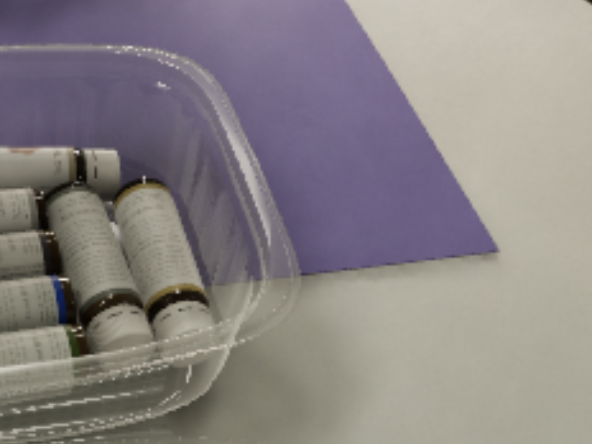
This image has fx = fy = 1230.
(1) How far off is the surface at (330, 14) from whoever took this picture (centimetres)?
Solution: 62.7
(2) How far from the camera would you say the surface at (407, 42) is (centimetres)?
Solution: 62.7
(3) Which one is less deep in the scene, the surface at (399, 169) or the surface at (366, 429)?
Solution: surface at (366, 429)
